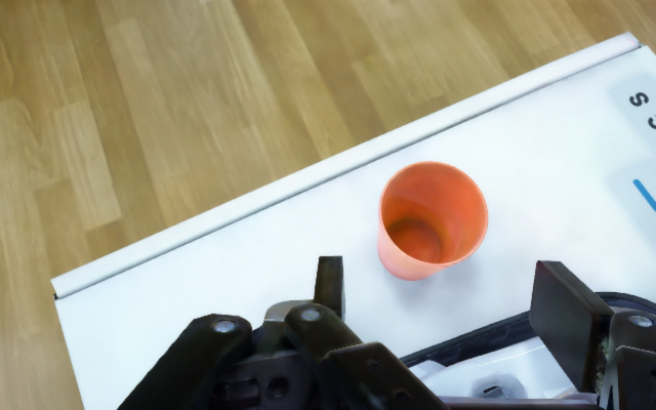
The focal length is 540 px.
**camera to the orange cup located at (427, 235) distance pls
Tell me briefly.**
Roughly 24.9 cm from the viewpoint.

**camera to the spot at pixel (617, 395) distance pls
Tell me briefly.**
Roughly 9.0 cm from the viewpoint.

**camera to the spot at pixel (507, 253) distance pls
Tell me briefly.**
Roughly 24.9 cm from the viewpoint.

